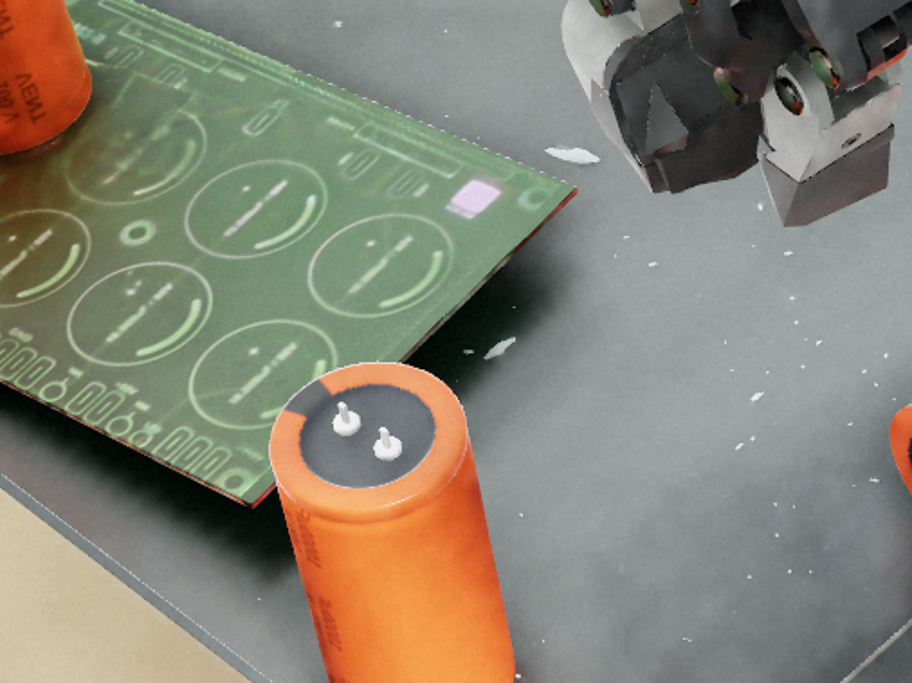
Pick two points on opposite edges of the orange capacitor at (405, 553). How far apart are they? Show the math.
Physical size: about 3.5 cm
Endpoints: (301, 580), (488, 533)
Size in the image = sqrt((488 - 301)^2 + (580 - 533)^2) = 193 px
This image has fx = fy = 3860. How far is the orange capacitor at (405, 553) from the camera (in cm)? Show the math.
Depth = focal length * physical size / size in the image = 3860 * 3.5 / 193 = 70.0 cm
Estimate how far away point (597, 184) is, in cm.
81.6
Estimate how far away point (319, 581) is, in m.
0.690
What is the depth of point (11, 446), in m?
0.782
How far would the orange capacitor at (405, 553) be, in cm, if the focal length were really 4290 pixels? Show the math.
Depth = focal length * physical size / size in the image = 4290 * 3.5 / 193 = 77.8 cm
